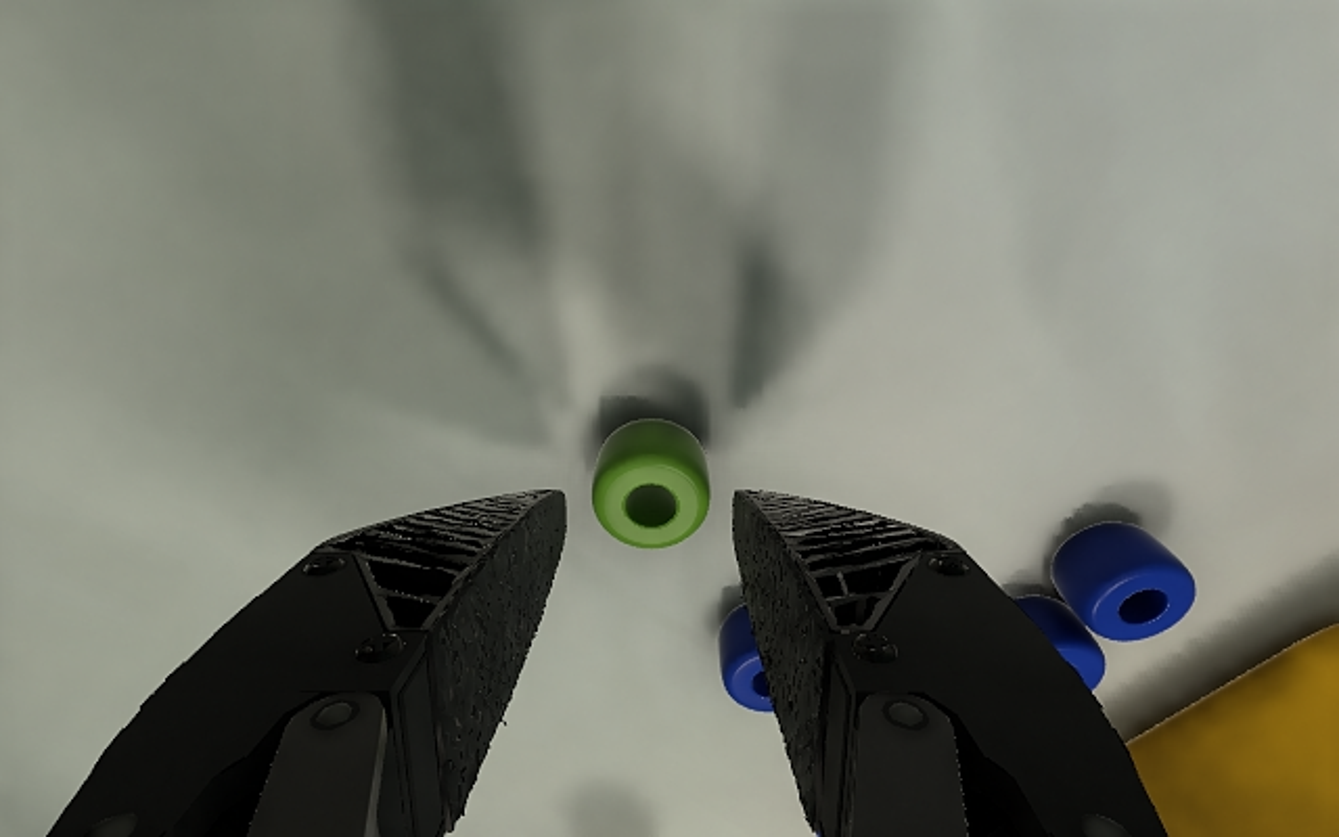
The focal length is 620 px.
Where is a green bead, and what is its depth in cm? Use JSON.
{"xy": [641, 478], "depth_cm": 13.8}
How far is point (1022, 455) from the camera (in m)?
0.159
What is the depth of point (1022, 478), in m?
0.163
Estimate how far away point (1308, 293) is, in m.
0.140
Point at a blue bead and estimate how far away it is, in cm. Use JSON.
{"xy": [1139, 605], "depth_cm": 16.4}
